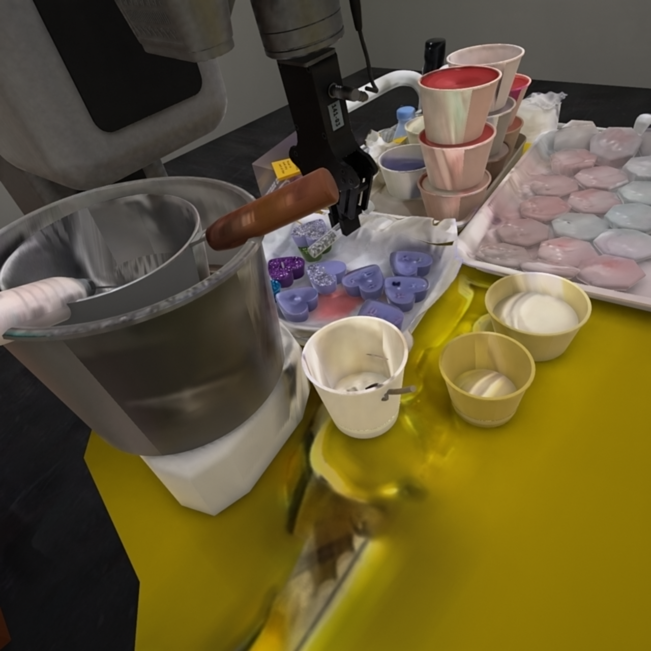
measured depth of the pale green octagonal disc at pixel (580, 223): 16 inches.
the large steel pot at pixel (137, 397) to the small cup at pixel (474, 364) dist: 8 inches.
the small cup at pixel (474, 364) physical width: 2 inches.
measured distance the pale green octagonal disc at pixel (580, 223) to the white cup at pixel (337, 362): 11 inches.
the small cup at pixel (474, 364)/the large steel pot at pixel (137, 397) farther from lens: The small cup.
